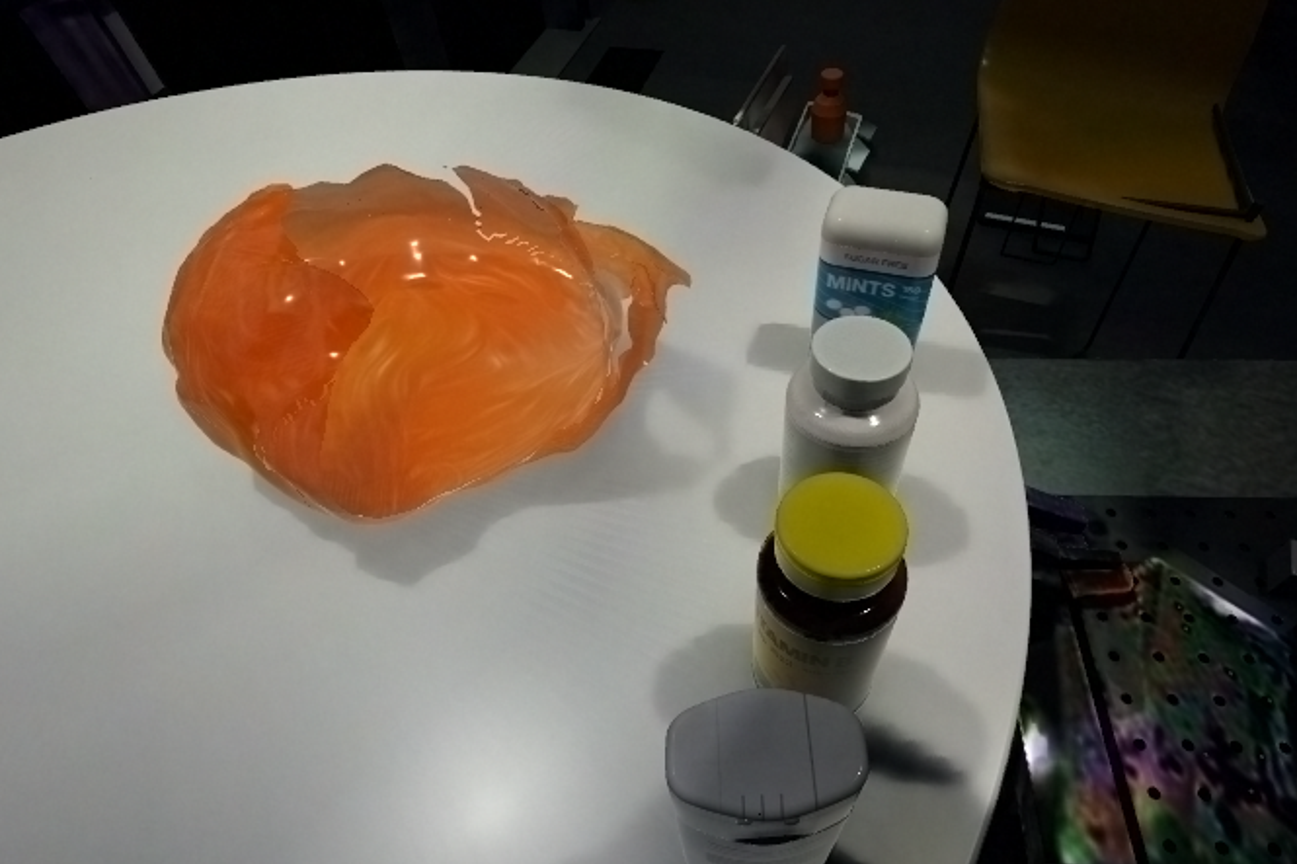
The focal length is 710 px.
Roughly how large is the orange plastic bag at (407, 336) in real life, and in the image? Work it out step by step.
Real size ~ 19.9 cm
Opposite edges: (210, 227), (590, 438)
Size in pixels = sqrt((590 - 210)**2 + (438 - 227)**2) = 435 px
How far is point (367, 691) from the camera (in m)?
0.298
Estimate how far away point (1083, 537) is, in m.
0.452
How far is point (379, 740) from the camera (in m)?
0.285
